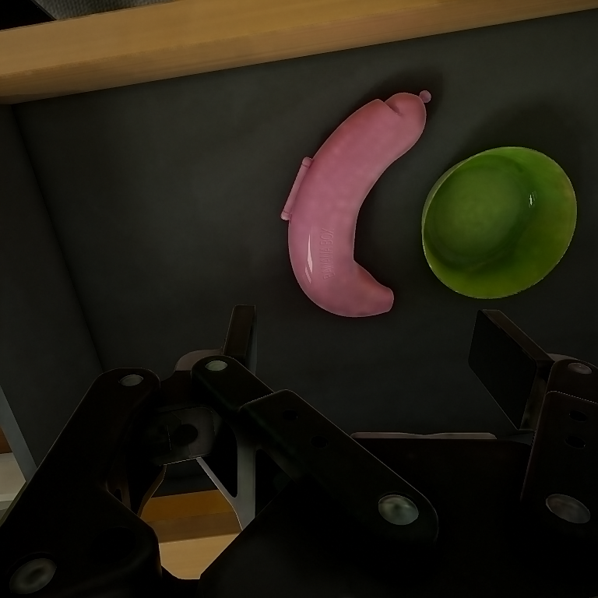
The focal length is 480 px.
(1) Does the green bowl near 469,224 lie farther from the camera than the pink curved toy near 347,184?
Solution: Yep.
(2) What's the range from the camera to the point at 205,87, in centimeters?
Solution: Somewhere near 37.8 centimeters.
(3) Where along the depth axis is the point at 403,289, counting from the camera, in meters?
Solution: Somewhere near 0.444 meters.
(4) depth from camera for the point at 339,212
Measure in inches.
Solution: I'd say 14.6 inches.
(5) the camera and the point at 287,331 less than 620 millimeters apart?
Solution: Yep.
